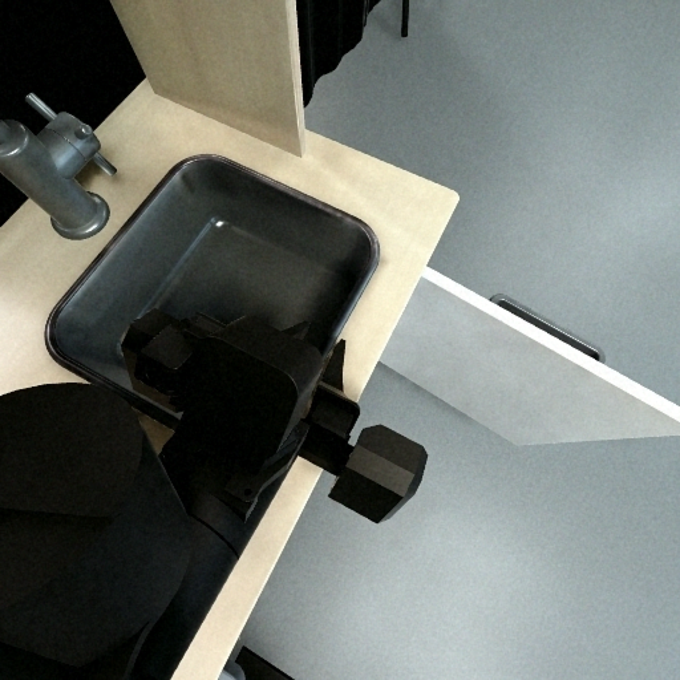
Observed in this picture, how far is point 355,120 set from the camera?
110.1cm

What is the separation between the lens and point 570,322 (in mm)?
914

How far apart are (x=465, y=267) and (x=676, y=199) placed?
0.670 m

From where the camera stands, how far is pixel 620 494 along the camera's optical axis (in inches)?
31.16

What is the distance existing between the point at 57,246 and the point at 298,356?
0.290 meters

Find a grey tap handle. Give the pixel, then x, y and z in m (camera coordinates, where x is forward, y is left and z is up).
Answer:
(79,138), at (0.277, 0.198, 0.153)

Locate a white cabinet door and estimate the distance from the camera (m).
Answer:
(506, 353), 0.424 m

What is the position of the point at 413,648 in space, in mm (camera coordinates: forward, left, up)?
(696, -141, -589)

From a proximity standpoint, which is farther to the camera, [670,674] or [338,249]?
[670,674]

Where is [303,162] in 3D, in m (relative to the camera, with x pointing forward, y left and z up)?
(0.350, 0.035, 0.170)

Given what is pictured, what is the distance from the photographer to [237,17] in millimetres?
257

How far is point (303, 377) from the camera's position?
0.489 feet

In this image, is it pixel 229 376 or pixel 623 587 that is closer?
pixel 229 376

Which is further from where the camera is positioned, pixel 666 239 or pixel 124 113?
pixel 666 239

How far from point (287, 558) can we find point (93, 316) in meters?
0.631

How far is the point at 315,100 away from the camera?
3.681ft

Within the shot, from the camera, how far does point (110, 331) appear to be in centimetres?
34.7

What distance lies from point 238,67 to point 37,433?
0.315m

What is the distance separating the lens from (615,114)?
3.723 ft
